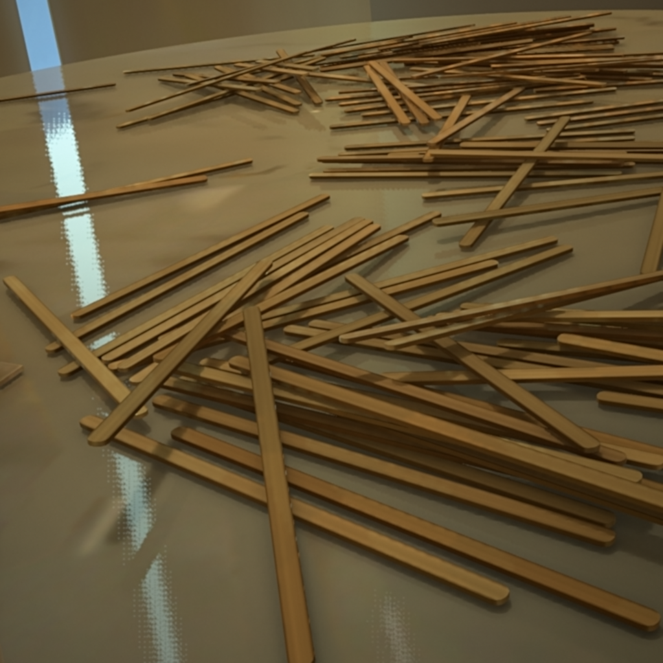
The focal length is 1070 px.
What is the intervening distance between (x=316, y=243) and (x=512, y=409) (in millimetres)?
142

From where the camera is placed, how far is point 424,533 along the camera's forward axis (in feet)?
0.742

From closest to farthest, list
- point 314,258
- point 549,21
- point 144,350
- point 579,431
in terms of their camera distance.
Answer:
point 579,431, point 144,350, point 314,258, point 549,21

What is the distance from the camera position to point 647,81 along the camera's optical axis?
560mm

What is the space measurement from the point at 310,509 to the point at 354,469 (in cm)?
2.0

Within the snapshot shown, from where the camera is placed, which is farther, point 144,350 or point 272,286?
point 272,286

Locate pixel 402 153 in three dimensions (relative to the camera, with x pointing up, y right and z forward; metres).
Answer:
(0.081, 0.032, 0.486)

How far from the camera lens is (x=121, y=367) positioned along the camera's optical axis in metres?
0.308

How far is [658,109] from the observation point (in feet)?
1.671

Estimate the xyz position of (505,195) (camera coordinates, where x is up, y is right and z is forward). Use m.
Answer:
(0.052, 0.066, 0.408)

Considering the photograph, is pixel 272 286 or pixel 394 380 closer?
pixel 394 380

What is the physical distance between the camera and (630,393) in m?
0.272

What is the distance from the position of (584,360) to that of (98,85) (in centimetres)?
49.9

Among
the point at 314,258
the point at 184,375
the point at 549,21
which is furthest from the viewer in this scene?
the point at 549,21

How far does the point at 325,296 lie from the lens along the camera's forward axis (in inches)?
13.62

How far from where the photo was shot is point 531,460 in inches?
9.07

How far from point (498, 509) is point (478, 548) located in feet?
0.047

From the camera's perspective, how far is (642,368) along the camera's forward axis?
0.274m

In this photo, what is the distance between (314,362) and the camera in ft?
0.948

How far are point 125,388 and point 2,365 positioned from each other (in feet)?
0.171

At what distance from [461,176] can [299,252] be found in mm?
98

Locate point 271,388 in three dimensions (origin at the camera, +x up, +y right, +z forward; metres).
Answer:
(-0.014, -0.015, 0.270)

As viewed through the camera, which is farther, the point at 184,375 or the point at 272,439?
the point at 184,375
